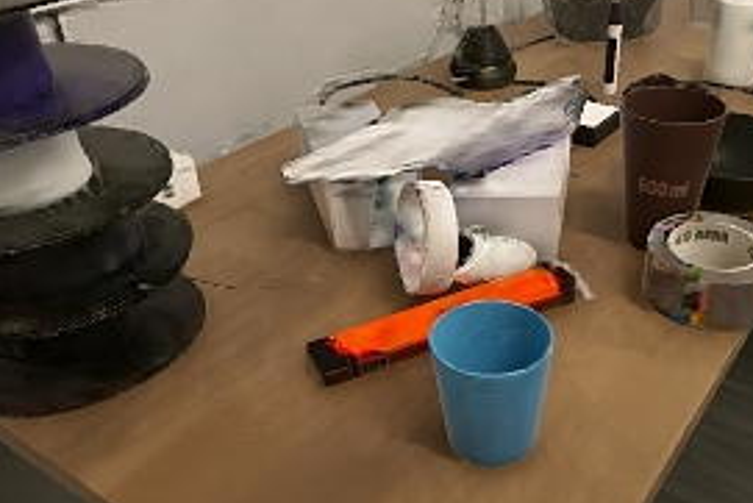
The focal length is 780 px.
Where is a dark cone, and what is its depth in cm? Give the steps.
Position in the image: (476, 65)
Edges: (470, 0), (486, 91)
Apparent size = √((486 - 470)² + (91 - 0)²) = 92 px
True size ≈ 12.2 cm
Distance = focal length · true size / apparent size = 780 · 12.2 / 92 = 103.4 cm
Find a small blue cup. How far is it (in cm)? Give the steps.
Position in the image: (498, 409)
Edges: (490, 300), (490, 466)
Apparent size = 466 - 300 = 166 px
True size ≈ 10.6 cm
Distance = focal length · true size / apparent size = 780 · 10.6 / 166 = 49.8 cm
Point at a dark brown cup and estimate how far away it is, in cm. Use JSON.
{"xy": [659, 157], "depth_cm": 65.1}
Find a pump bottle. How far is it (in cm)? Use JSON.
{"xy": [734, 59], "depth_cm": 105.9}
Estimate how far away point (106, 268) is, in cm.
54.9
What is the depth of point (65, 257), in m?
0.53
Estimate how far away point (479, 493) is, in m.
0.48
